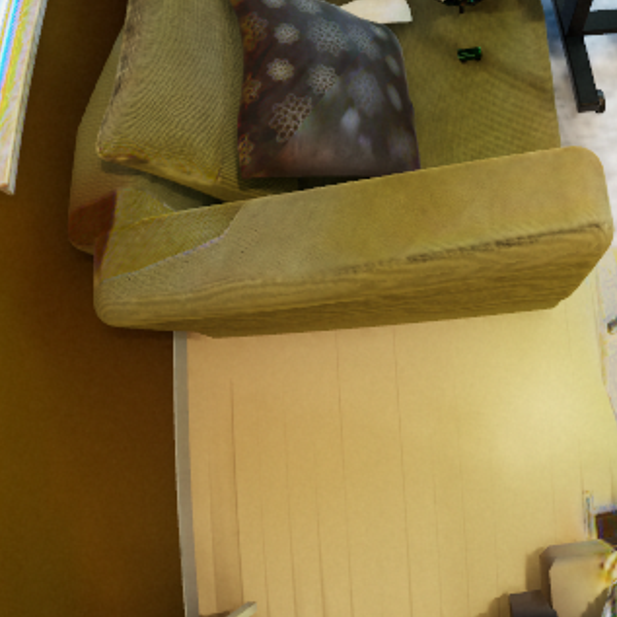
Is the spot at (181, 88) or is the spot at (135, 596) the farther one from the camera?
spot at (135, 596)
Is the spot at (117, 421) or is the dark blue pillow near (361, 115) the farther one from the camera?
spot at (117, 421)
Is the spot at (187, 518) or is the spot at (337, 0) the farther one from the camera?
spot at (187, 518)
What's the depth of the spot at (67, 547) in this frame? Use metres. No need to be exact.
1.3
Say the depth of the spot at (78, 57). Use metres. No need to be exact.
1.4
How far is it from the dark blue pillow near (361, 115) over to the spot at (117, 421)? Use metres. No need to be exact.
0.9
